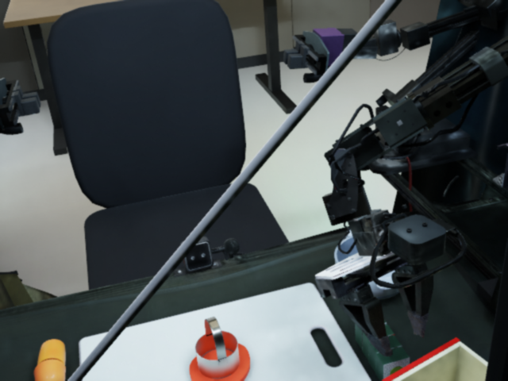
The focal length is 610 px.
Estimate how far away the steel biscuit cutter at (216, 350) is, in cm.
80.7
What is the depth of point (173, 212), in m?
1.447
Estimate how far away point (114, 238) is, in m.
1.368
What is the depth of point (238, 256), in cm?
104.5
